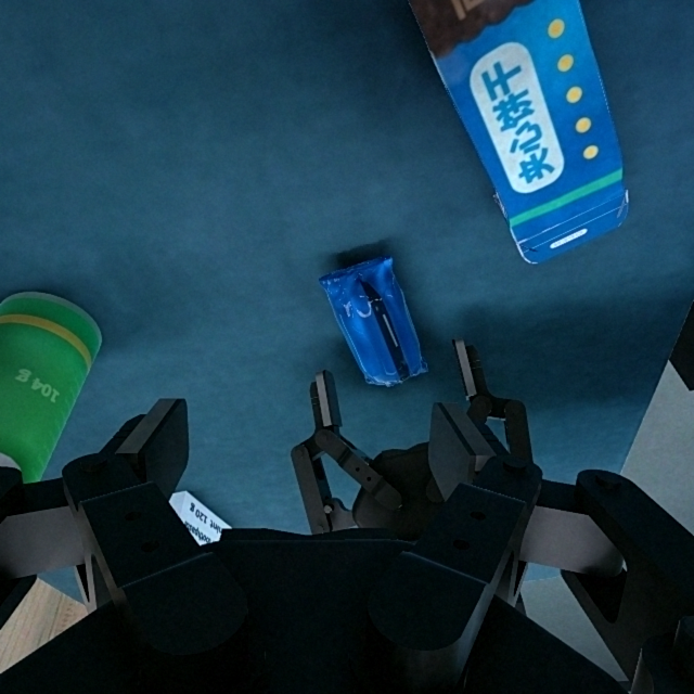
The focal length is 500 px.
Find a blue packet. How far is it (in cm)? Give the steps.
Location: (373, 324)
Edges: (343, 335), (409, 313)
Apparent size = √((409 − 343)² + (335 − 313)²) = 70 px
True size ≈ 4.3 cm
Depth = focal length × true size ÷ apparent size = 500 × 4.3 ÷ 70 = 30.7 cm
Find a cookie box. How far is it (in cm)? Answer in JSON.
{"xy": [572, 198], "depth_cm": 22.9}
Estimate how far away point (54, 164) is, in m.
0.26
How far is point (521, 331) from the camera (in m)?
0.36
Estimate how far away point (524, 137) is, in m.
0.21
